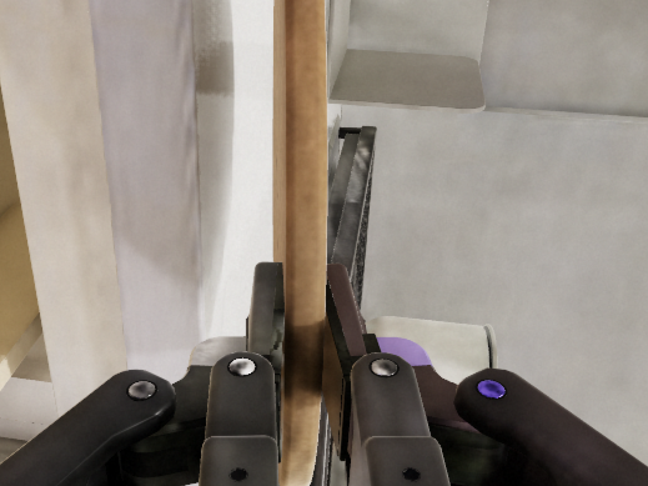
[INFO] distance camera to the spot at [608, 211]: 973 millimeters
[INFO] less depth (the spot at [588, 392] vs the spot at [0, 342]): The spot at [0, 342]
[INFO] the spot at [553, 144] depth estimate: 939 millimeters
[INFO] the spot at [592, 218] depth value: 980 millimeters
